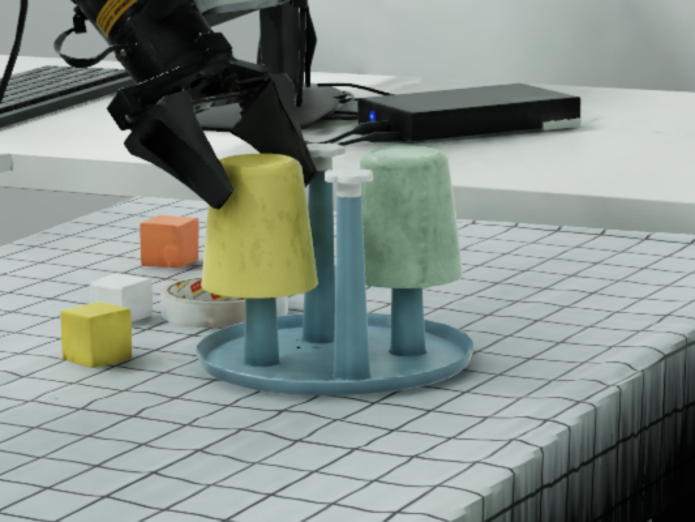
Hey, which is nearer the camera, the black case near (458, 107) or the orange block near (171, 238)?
The orange block

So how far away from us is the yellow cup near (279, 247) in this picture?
Roughly 1.59 metres

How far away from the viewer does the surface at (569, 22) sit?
Roughly 3.00 metres

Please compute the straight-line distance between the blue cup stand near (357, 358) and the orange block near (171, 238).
Roughly 0.37 metres

